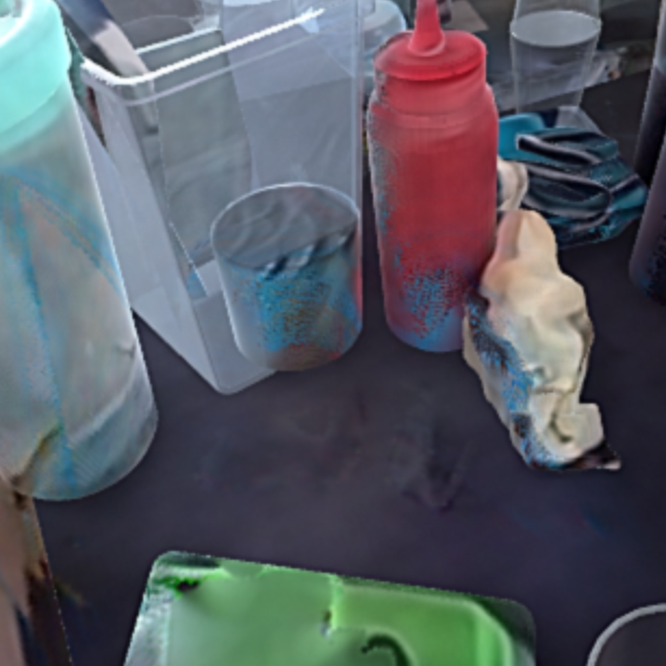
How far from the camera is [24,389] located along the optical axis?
1.122ft

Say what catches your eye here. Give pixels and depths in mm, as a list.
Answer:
- mint-lidded container (53,341): 334 mm
- clear overturned cup (573,7): 550 mm
- red squeeze bottle (458,211): 389 mm

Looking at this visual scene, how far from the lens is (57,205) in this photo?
1.015 ft

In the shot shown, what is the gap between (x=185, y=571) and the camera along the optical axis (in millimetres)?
358

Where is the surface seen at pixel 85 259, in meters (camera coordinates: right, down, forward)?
(-0.108, -0.031, 0.333)

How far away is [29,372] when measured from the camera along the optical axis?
1.104 feet

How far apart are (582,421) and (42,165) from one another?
27.8 centimetres

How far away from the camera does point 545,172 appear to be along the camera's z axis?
1.632 feet

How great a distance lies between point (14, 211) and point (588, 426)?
11.19 inches

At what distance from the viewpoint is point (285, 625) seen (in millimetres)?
333

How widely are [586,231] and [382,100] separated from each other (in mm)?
196

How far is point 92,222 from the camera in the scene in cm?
33.5

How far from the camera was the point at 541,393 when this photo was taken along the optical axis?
0.393 m

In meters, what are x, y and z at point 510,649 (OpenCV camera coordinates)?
(0.074, 0.134, 0.316)
